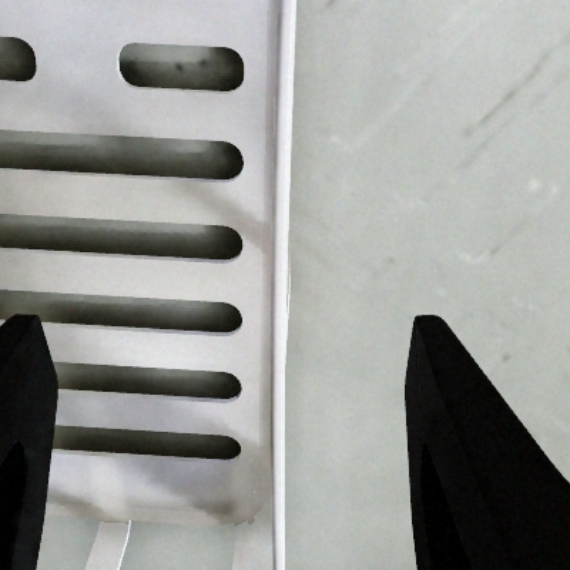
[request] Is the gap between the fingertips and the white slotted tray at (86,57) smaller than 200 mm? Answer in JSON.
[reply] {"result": true}
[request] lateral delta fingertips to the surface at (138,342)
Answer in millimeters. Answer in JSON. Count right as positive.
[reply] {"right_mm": -28}
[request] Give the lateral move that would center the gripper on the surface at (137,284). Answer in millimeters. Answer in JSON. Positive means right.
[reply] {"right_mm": -27}
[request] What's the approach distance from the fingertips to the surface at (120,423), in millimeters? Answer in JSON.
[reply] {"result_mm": 60}
